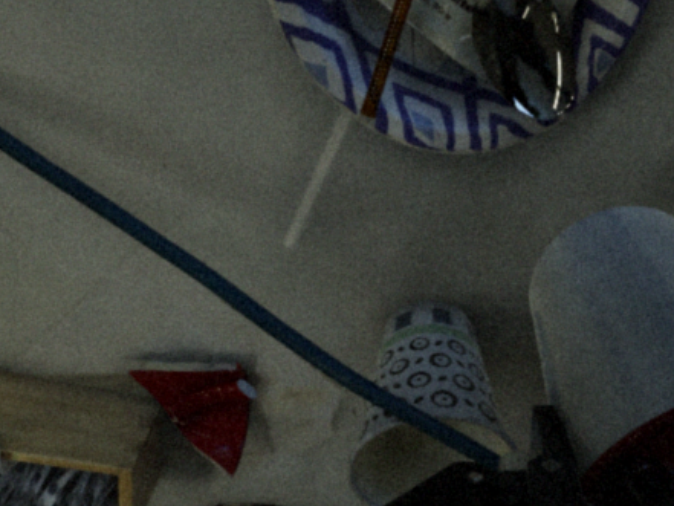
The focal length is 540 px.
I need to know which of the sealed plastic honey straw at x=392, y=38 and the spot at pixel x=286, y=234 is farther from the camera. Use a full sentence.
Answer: Of the two, the sealed plastic honey straw at x=392, y=38 and the spot at pixel x=286, y=234, the farther is the spot at pixel x=286, y=234.
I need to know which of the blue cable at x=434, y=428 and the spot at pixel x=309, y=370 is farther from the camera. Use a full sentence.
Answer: Of the two, the blue cable at x=434, y=428 and the spot at pixel x=309, y=370, the farther is the spot at pixel x=309, y=370.
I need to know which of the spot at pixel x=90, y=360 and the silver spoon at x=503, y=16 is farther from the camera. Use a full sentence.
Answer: Of the two, the spot at pixel x=90, y=360 and the silver spoon at x=503, y=16, the farther is the spot at pixel x=90, y=360.
